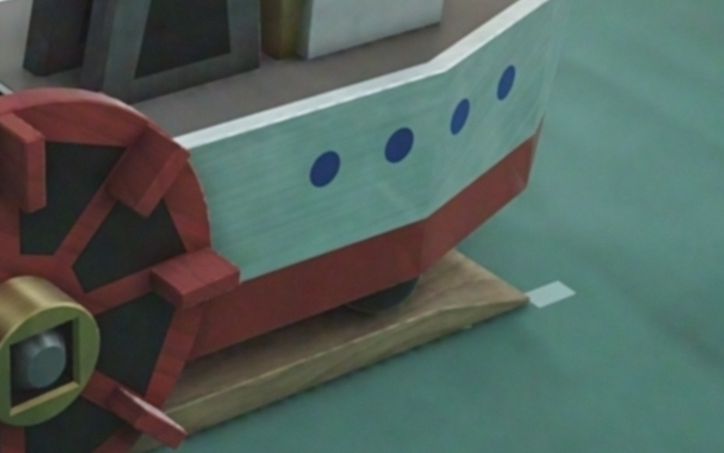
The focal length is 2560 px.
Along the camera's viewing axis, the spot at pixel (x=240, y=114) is 370 mm out.
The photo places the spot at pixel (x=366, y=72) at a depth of 386 mm.
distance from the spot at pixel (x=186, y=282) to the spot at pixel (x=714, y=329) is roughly 122 mm
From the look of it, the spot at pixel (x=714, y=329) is 434 mm from the camera.
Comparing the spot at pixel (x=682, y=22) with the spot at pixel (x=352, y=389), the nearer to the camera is the spot at pixel (x=352, y=389).
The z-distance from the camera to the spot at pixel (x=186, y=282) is 345 mm.
